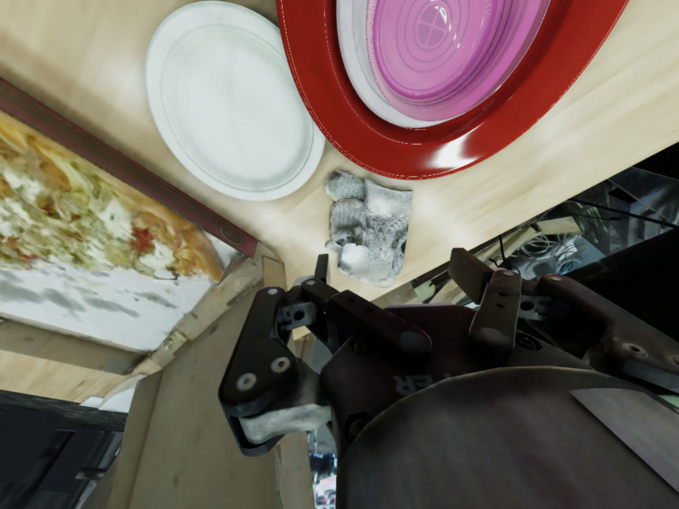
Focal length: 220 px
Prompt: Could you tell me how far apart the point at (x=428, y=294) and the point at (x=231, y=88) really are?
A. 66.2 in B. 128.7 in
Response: A

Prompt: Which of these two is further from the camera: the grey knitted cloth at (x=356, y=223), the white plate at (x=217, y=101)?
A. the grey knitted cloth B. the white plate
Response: A

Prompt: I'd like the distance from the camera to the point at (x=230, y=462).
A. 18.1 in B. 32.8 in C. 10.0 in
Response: C

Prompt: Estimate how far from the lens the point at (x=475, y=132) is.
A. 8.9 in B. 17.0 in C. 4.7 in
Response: A

